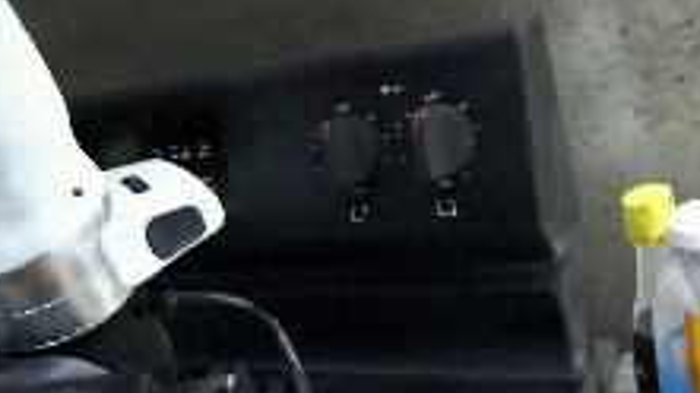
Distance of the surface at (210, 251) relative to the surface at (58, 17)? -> about 31.4 cm
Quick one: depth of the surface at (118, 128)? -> about 88.5 cm
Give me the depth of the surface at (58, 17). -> about 100.1 cm
